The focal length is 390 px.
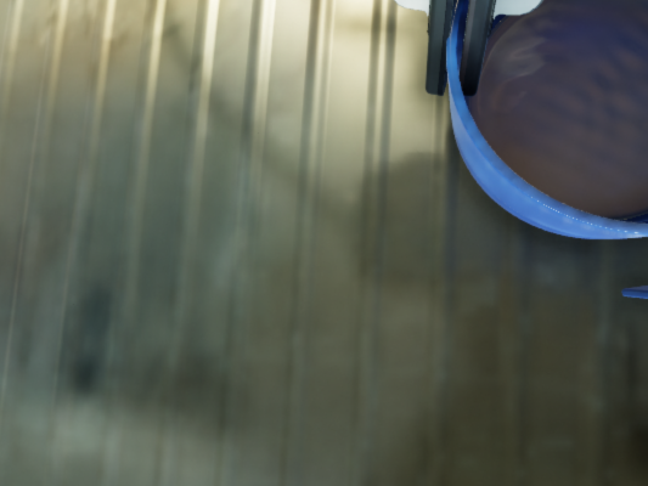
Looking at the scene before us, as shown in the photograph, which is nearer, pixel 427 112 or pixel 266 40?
pixel 427 112

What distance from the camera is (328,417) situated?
0.162 meters

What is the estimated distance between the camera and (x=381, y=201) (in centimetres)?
16.1

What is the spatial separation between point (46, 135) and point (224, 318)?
0.135 meters

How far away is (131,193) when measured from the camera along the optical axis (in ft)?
0.647

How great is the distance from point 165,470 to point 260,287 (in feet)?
0.293

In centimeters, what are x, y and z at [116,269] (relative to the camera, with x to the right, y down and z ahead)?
(-9.5, 1.2, 19.8)

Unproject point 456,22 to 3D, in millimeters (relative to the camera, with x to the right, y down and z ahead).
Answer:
(39, -64, 108)

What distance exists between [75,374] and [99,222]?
7.2 cm

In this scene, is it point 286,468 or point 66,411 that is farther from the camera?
point 66,411

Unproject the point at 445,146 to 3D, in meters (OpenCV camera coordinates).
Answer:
(0.050, -0.040, 0.154)

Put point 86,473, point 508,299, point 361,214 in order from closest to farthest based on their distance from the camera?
point 508,299 < point 361,214 < point 86,473

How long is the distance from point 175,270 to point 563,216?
0.159m

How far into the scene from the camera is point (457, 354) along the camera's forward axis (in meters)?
0.148

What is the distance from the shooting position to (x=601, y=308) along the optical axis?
13.3 centimetres

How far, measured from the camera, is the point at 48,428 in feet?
0.666

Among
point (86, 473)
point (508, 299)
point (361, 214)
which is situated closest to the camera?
point (508, 299)

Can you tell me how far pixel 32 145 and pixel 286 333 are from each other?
16.5cm

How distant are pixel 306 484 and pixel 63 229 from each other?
0.542 ft

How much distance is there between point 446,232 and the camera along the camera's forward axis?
152mm

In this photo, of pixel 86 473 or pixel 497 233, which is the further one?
pixel 86 473

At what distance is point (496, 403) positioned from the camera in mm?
143

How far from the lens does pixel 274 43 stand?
18.2cm
